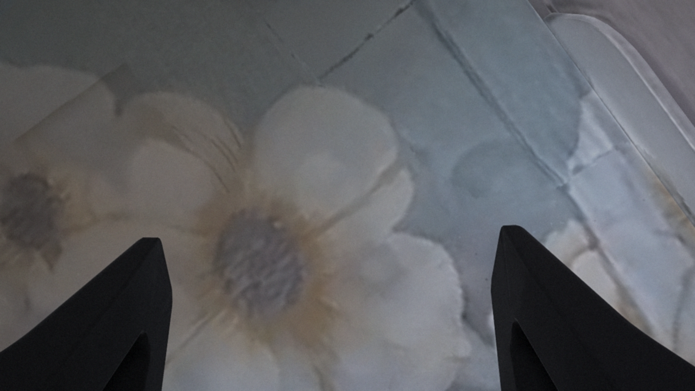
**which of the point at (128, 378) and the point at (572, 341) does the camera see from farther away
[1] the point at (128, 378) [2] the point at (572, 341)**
1

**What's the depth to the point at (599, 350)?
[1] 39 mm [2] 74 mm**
2

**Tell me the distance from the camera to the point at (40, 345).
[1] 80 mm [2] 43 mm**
1

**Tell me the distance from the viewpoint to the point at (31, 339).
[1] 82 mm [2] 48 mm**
1

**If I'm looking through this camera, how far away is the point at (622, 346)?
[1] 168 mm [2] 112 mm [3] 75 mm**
3

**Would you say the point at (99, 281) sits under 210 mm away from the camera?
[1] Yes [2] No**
1

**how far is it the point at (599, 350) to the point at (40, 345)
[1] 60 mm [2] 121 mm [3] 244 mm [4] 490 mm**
1

